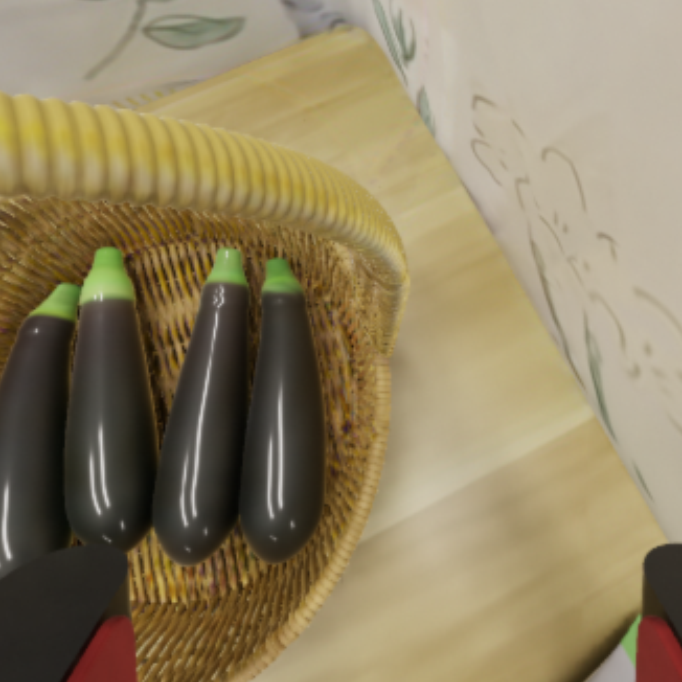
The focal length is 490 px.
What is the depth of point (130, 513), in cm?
23.9
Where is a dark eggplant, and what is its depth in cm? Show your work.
Pixel: (201, 501)
Endpoints: (189, 566), (222, 247)
Apparent size = sqrt((222 - 189)^2 + (566 - 247)^2) = 321 px
Physical size: about 16.1 cm
Depth = focal length * physical size / apparent size = 490 * 16.1 / 321 = 24.6 cm
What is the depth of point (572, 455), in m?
0.29
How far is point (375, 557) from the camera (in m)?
0.28
